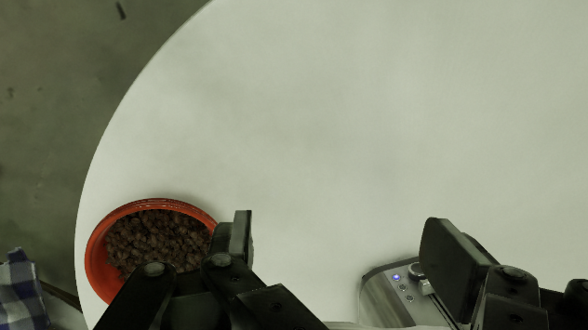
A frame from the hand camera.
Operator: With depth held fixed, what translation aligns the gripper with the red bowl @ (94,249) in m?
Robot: The offset is 0.214 metres to the left and 0.150 metres down.
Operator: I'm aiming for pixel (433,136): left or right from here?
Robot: Right, that's it.
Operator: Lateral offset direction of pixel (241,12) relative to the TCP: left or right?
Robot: Left, I think.
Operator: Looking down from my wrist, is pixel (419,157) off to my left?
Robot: nope
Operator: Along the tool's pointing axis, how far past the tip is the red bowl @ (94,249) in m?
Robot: Estimated 0.241 metres.
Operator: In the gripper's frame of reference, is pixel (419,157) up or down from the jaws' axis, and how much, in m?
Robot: For the arm to point straight at pixel (419,157), its up/down shift in the gripper's own frame is 0.075 metres down.
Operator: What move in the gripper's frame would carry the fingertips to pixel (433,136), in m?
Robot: Using the gripper's own axes, the move from the fingertips to pixel (433,136) is 0.183 metres to the right, 0.047 metres down and 0.361 metres forward.
